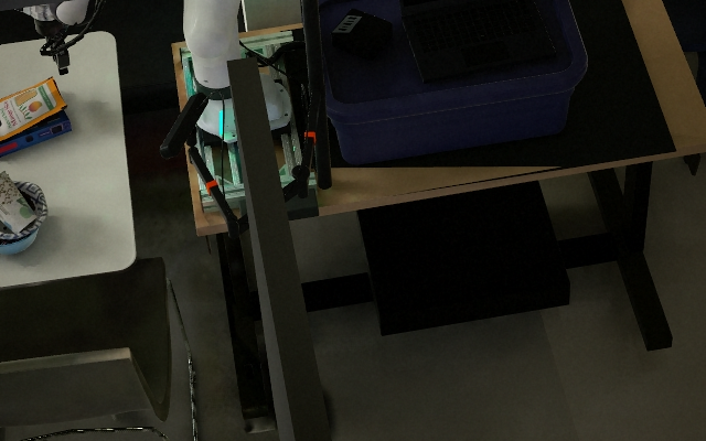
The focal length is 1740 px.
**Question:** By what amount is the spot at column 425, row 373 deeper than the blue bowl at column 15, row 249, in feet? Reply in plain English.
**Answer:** My estimate is 2.2 ft.

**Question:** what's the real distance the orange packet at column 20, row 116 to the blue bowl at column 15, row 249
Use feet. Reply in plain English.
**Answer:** Looks like 1.2 ft.

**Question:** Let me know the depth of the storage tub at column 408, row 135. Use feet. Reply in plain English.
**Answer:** 12.9 ft.

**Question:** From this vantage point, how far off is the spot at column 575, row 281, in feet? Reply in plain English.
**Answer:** 15.3 ft from the camera.

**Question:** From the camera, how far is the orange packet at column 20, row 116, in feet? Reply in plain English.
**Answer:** Close to 13.2 ft.

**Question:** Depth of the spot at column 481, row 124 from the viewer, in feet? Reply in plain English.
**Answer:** It's roughly 12.9 ft from the lens.

